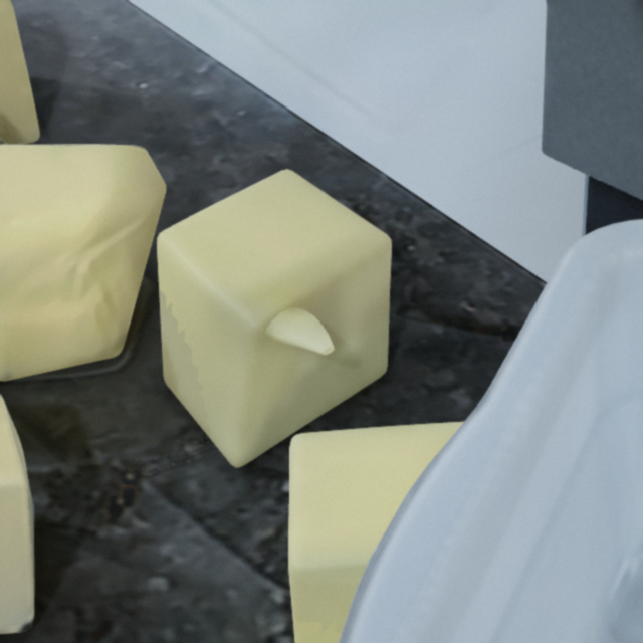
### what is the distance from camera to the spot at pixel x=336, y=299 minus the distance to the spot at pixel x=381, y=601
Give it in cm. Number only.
24.5

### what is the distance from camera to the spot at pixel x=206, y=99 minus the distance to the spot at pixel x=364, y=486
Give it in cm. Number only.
37.2

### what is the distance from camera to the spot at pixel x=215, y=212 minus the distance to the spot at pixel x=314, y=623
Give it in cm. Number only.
13.8

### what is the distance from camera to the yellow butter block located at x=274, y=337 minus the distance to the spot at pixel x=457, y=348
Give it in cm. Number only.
-11.1

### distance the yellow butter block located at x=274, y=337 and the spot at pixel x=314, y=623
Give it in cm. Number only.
13.3

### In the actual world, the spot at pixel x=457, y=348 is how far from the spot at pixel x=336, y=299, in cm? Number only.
10.2

